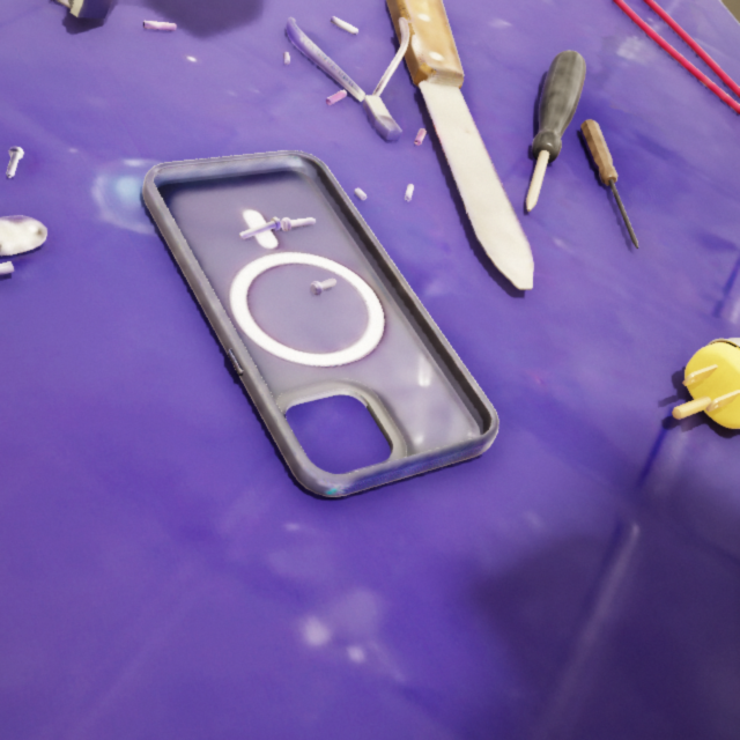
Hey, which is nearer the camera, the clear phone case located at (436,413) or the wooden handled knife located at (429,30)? The clear phone case
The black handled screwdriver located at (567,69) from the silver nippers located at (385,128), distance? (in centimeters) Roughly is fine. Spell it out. Eleven centimetres
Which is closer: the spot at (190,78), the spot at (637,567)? The spot at (637,567)
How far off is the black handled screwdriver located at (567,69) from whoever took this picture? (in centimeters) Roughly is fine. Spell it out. Fifty-three centimetres
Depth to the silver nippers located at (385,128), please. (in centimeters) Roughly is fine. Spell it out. Forty-seven centimetres
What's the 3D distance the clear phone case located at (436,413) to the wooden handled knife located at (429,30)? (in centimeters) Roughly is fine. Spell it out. Twenty-four centimetres
